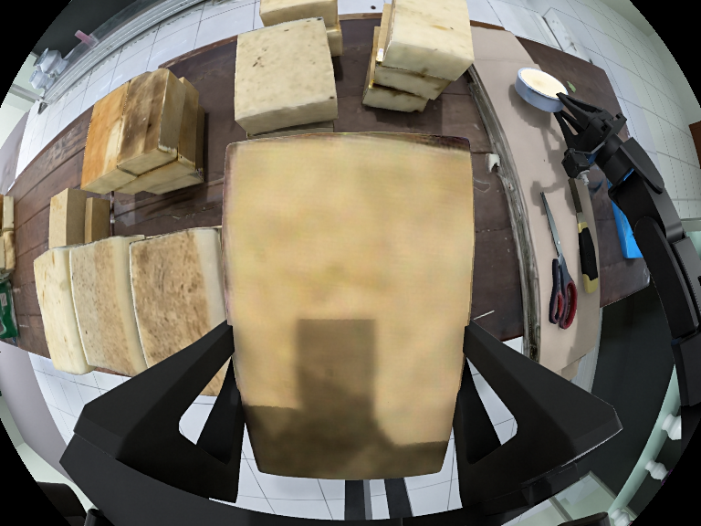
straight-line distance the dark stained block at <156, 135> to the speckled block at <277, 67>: 14.4 centimeters
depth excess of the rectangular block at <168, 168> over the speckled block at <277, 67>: 6.2 centimeters
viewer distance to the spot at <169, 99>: 21.2 centimeters
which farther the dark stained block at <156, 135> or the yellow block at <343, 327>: The dark stained block
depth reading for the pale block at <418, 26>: 19.8 centimeters
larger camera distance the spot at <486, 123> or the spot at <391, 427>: The spot at <486, 123>
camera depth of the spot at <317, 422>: 8.5 centimeters
